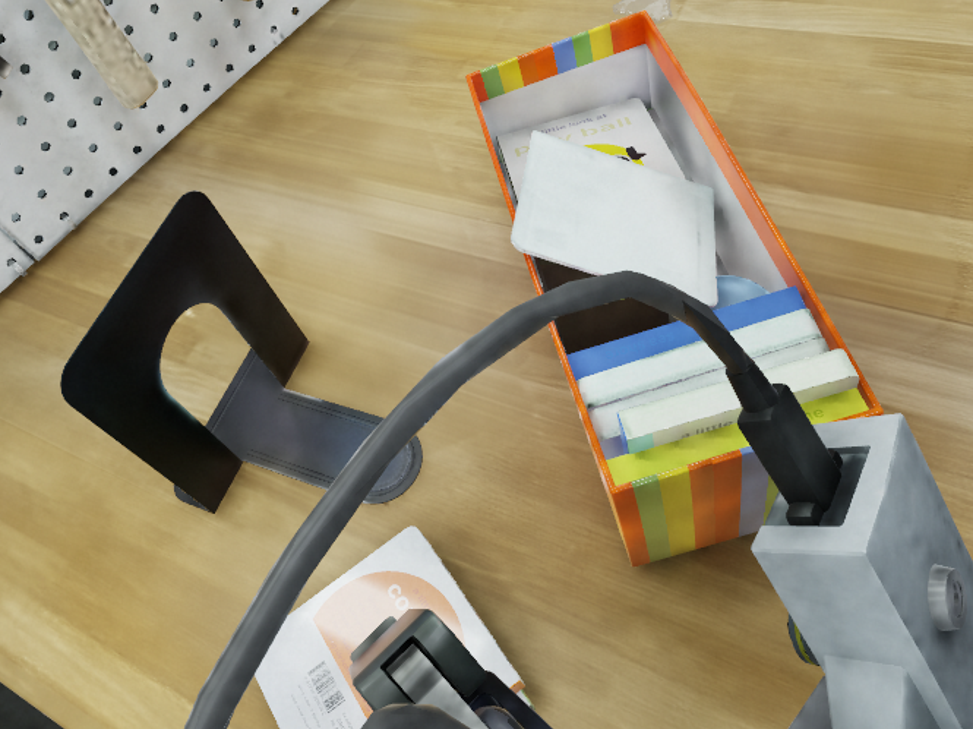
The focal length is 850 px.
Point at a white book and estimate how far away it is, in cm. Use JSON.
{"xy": [631, 211], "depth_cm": 41.9}
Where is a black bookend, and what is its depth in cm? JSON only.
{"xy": [126, 344], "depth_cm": 38.9}
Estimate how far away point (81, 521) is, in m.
0.506
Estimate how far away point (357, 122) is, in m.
0.633
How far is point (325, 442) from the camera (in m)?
0.486
